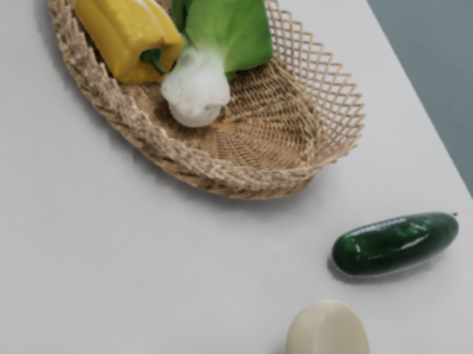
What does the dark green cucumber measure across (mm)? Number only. 44
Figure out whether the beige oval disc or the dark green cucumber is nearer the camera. beige oval disc
